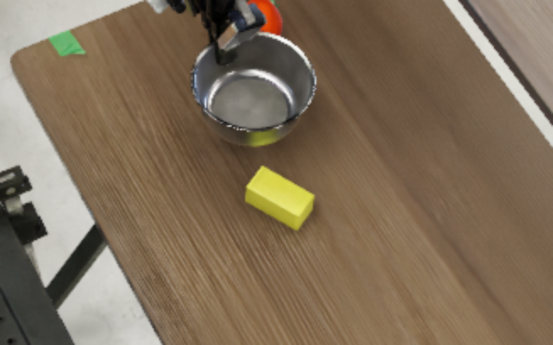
**More than 1 m between the camera and the silver metal container @ column 261, row 82? (yes/no)**
Yes

**More than 0.75 m between the camera and pixel column 520, row 207? (yes/no)**
Yes

**More than 3.1 m between the camera and pixel column 330, row 261? (yes/no)**
No

